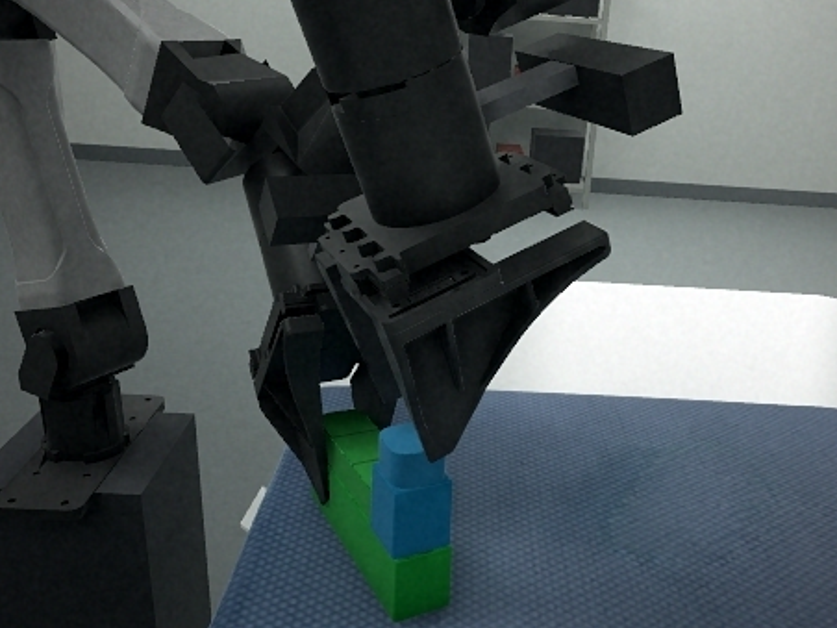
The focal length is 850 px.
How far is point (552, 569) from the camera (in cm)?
48.7
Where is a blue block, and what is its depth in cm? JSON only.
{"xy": [421, 517], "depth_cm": 42.4}
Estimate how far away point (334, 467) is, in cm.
49.5
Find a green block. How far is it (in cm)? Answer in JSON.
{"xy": [350, 451], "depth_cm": 48.1}
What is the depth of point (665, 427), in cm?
65.9
